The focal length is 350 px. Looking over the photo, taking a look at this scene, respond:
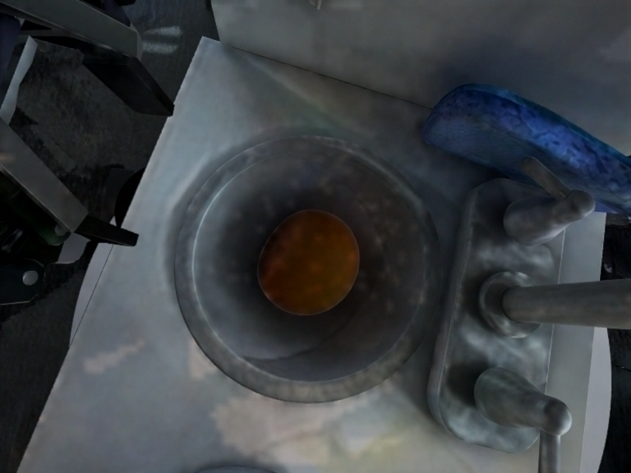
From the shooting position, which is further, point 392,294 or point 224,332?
point 392,294

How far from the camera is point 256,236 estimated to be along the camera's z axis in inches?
10.59

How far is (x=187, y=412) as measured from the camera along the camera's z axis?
0.194 m

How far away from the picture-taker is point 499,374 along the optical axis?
7.05 inches

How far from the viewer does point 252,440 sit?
194 millimetres

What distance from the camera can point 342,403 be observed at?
202mm

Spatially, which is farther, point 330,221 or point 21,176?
point 330,221

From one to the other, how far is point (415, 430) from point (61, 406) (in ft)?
0.641

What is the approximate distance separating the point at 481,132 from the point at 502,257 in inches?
2.99

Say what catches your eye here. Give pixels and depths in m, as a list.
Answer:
- toy orange (303, 248): 0.215 m

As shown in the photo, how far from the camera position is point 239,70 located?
240mm

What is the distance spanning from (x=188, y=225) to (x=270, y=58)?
12.9cm

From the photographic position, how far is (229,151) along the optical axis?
227mm

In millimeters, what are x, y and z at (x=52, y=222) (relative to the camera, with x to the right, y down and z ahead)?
(-88, -5, 118)

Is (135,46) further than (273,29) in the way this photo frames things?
No

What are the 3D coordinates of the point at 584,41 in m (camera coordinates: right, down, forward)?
(0.129, -0.094, 0.169)

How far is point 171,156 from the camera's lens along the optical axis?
0.732 ft

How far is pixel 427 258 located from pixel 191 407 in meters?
0.163
